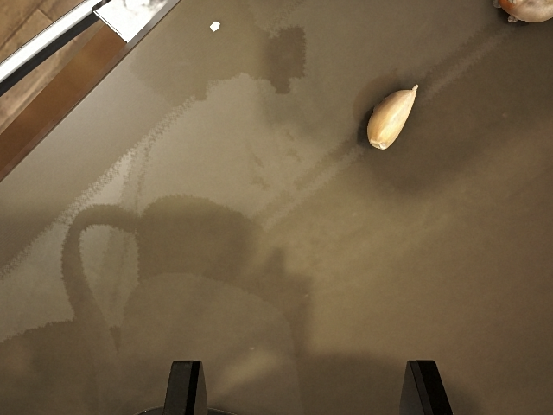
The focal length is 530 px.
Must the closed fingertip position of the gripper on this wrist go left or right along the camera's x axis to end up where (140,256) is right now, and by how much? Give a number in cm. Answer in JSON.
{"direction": "left", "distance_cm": 7.6}

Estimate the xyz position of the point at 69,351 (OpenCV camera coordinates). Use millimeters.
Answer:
(-115, 80, 292)

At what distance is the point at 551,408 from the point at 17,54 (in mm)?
417

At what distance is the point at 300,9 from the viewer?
0.704 feet

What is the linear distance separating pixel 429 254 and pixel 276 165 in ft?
0.34

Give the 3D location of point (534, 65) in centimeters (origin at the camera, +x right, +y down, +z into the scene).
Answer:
(11.7, -6.4, 23.9)

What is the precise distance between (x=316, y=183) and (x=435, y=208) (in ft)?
0.21

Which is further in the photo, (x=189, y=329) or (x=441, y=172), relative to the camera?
(x=189, y=329)

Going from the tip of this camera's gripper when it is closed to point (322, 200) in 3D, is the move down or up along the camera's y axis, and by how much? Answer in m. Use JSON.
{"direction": "up", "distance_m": 0.048}

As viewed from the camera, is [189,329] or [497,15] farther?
[189,329]

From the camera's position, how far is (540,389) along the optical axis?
0.36m

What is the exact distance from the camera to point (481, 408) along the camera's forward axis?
36.0 cm

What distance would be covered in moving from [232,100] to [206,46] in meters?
0.03

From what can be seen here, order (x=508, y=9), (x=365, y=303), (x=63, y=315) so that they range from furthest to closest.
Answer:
(x=365, y=303), (x=63, y=315), (x=508, y=9)

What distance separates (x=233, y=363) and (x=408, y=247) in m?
0.12

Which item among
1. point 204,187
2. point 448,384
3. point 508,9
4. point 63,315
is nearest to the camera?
point 508,9

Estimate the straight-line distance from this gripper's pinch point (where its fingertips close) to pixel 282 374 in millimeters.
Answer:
190

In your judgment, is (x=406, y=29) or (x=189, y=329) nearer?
(x=406, y=29)

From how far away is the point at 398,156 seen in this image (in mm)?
254

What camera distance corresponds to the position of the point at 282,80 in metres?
0.23

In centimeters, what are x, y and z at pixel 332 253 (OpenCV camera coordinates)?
(3.0, 2.4, 27.9)

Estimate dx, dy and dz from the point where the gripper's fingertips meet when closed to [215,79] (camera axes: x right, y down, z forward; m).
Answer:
(-0.033, -0.099, 0.085)

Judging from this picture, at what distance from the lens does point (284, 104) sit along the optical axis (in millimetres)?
234

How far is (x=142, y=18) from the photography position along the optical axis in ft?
0.98

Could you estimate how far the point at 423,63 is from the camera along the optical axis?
0.762ft

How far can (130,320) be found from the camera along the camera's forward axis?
286 millimetres

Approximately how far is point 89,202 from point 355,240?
134 mm
